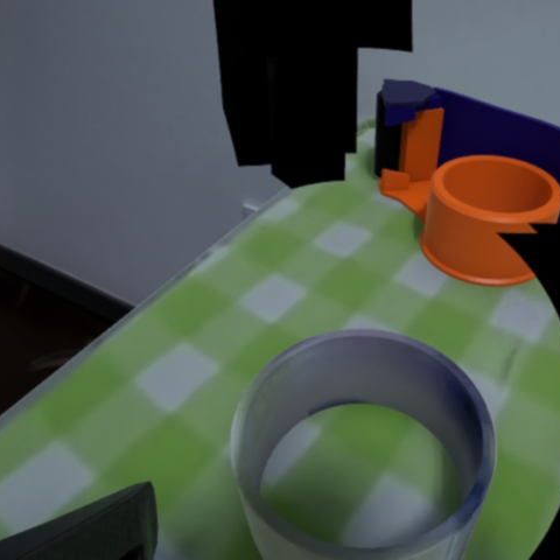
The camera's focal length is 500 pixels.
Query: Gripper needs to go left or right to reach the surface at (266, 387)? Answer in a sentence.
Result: Horizontally, the surface at (266, 387) is offset from the gripper to the left.
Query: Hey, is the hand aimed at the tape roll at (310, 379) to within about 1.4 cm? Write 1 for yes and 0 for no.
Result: 0
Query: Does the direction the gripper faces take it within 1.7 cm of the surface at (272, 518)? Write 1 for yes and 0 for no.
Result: 0
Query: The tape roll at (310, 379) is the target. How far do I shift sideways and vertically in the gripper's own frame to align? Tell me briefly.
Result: Go 2.3 cm left and 1.3 cm down.
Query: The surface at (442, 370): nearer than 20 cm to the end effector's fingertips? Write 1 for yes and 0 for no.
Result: 1
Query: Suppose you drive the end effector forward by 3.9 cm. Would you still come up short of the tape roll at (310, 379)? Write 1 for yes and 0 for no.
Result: 1
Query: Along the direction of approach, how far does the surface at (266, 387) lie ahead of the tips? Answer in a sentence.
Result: Depth-wise, along the approach, the surface at (266, 387) lies in front of the fingers by 7.5 cm.
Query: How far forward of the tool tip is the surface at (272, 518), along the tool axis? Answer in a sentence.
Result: Along where the gripper points, the separation between its tips and the surface at (272, 518) is 3.0 cm.
